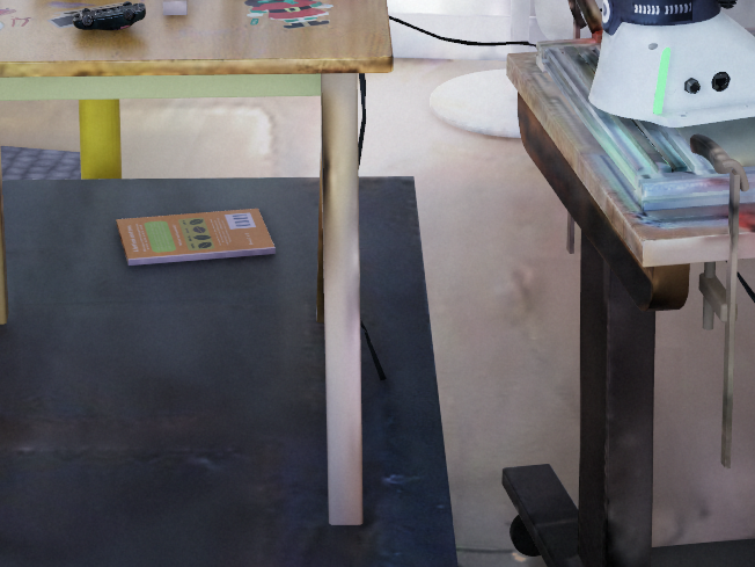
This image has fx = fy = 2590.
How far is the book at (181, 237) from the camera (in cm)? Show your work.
Actual size ≈ 19.3 cm
Edge pixels: (121, 242), (267, 231)
Size in the image = √((267 - 121)² + (242 - 231)²) = 146 px
Depth = focal length × actual size / size in the image = 2590 × 19.3 / 146 = 342.4 cm
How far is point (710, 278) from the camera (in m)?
2.775
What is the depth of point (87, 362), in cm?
307.3
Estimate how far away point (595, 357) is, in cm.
304.8
